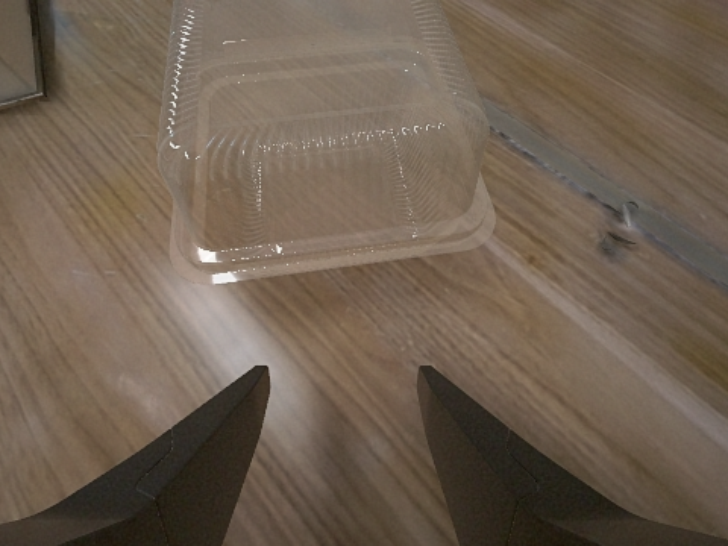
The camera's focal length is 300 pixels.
what depth is the clear clamshell container near 243,123 at 8.5cm
Please tell me the depth of point 167,328 as seen from the camera. 14.5cm
The clear clamshell container near 243,123 to point 561,149, how far? 20.3cm
What is the distance between the camera and point 590,472? 13.3cm
What's the 3D distance point 674,43 to point 575,366? 28.2cm
Depth reading at point 709,279? 17.1cm
How far is point 575,366 from me, looking through this camera? 15.0cm
So how far away from us is point 511,41 in this picture? 23.9cm
